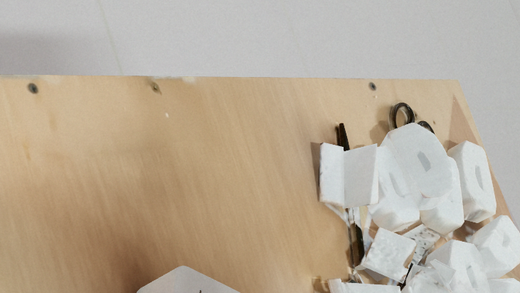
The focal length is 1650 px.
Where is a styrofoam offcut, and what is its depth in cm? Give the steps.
Position in the image: (338, 176)
Opposite edges: (319, 175), (378, 175)
Span in the image = 378 - 319 = 59 px
Real span ≈ 4.8 cm
Depth = focal length · real span / span in the image = 1650 · 4.8 / 59 = 134.2 cm
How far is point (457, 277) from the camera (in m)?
1.368
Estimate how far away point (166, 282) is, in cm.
113.9
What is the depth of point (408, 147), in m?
1.435
